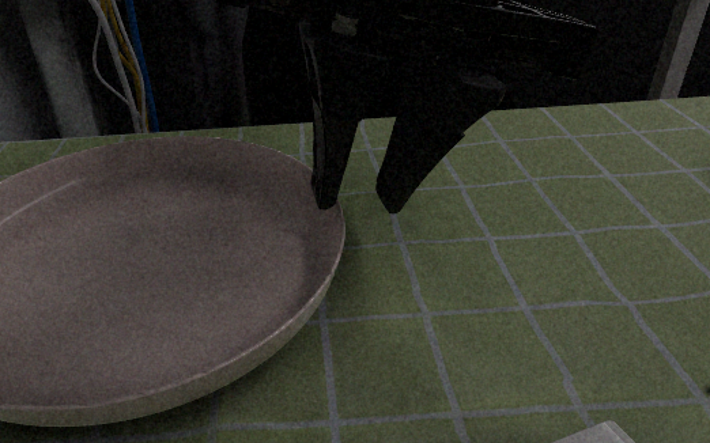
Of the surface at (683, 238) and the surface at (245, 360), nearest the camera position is the surface at (245, 360).
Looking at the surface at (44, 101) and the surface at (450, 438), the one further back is the surface at (44, 101).
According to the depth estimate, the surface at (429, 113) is 22.6 centimeters from the camera.
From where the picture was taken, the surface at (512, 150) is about 34.3 centimeters away.
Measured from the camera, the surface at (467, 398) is 19.4 centimeters away.
